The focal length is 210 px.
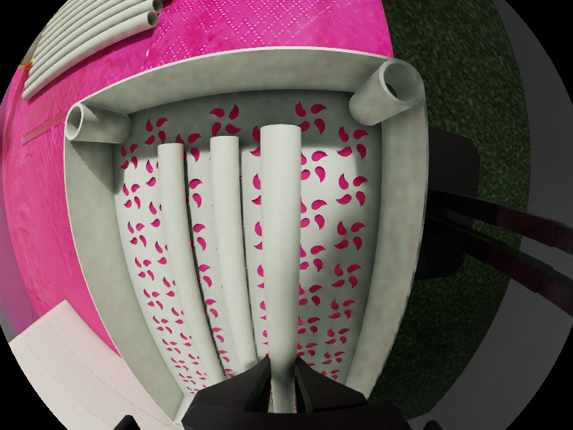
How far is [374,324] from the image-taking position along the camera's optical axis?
0.436 ft

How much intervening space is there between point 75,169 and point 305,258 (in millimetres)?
178

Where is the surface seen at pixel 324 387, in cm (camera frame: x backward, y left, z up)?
(-6.2, -1.5, -6.7)

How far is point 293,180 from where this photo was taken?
8.4 centimetres

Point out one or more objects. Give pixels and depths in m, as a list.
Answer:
- white plastic tube [278, 225]: 0.086 m
- white perforated tray [383, 103]: 0.083 m

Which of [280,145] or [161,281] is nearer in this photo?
[280,145]

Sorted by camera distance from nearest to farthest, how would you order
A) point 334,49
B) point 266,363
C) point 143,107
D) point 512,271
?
1. point 334,49
2. point 266,363
3. point 143,107
4. point 512,271

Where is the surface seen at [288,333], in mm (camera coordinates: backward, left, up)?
(-99, -1, -62)

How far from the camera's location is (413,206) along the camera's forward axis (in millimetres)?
94

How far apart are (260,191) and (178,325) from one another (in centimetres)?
14.7

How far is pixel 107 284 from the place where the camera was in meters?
0.120

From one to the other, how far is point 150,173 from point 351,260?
161 millimetres

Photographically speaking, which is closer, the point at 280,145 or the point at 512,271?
the point at 280,145

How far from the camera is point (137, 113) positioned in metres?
0.122

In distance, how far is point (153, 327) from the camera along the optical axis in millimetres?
164

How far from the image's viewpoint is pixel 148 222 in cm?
14.0

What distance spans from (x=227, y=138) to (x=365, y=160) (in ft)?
0.290

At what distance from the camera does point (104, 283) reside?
0.118 meters
